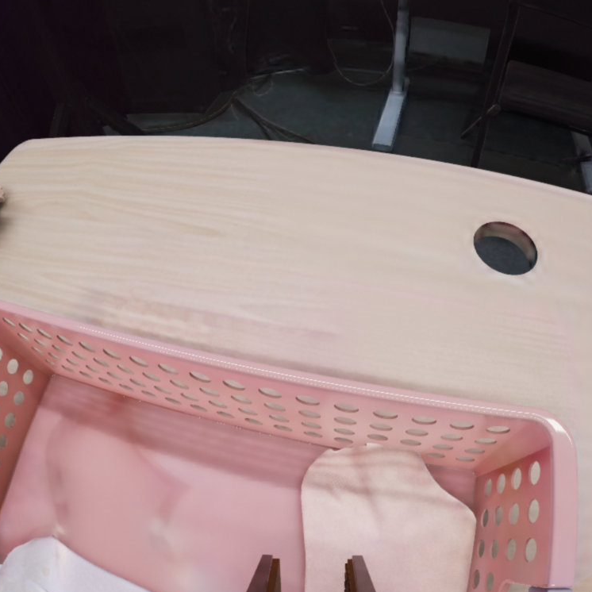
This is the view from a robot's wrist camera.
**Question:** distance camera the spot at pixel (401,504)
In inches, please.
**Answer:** 7.0 inches.

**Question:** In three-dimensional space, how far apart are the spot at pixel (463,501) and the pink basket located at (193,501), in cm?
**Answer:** 14.0 centimetres.

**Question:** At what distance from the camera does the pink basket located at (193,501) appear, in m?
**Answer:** 0.198 metres.

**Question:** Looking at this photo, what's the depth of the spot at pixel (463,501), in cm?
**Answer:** 18.5 centimetres.

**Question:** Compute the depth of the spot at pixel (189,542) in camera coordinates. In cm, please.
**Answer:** 18.5 centimetres.

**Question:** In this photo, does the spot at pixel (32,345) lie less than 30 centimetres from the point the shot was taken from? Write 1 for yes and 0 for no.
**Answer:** 1

